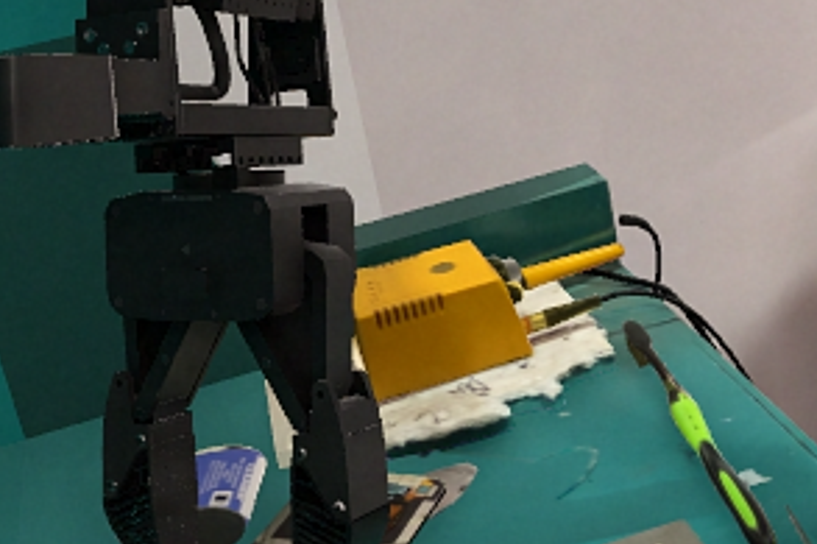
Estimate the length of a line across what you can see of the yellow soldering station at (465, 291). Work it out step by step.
Physical size ≈ 6.8 cm
Endpoints: (452, 246), (488, 367)
Apparent size = √((488 - 452)² + (367 - 246)²) = 126 px
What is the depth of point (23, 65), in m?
0.391
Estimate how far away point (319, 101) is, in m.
0.540
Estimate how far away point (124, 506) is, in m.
0.517
